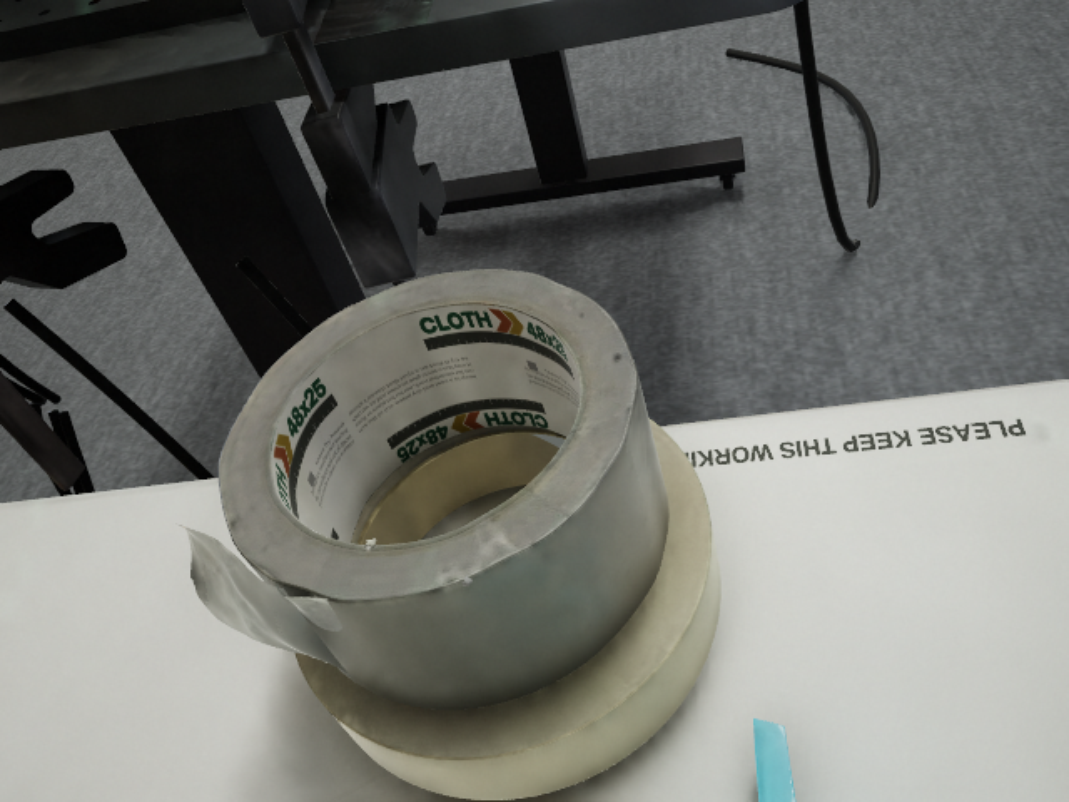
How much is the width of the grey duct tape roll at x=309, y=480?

11.1 centimeters

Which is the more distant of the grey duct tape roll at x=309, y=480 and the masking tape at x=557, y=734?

The grey duct tape roll

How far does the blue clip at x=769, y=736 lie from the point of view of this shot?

20.1 centimeters

